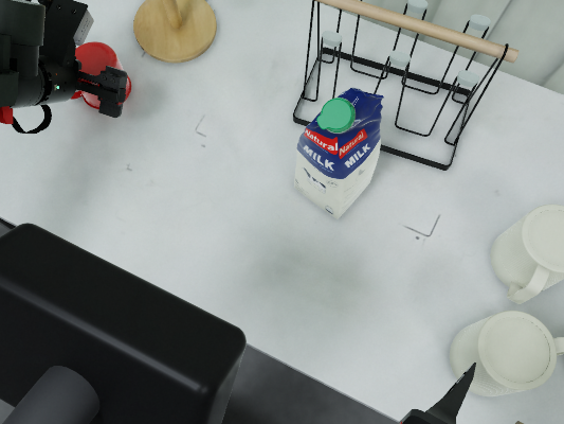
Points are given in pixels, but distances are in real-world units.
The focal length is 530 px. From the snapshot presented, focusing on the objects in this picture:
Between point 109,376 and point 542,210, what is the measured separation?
0.52 metres

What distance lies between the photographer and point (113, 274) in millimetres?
290

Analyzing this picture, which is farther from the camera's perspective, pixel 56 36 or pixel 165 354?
pixel 56 36

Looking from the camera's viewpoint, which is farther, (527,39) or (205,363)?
(527,39)

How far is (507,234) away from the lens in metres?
0.64

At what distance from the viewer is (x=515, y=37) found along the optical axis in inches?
28.61

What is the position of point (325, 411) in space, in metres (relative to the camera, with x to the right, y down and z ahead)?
(0.107, 0.492, 1.309)

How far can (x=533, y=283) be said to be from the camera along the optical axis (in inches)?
22.68

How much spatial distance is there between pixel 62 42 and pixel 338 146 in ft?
1.16

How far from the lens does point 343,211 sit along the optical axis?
695 mm

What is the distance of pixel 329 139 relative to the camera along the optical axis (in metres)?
0.56

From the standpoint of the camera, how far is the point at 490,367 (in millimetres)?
539

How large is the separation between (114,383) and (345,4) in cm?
49.5

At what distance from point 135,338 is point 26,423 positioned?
0.226 ft

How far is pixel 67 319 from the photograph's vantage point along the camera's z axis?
26.3 cm

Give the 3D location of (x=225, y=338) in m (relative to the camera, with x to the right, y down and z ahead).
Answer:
(-0.029, 0.065, 0.273)

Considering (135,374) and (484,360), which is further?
(484,360)

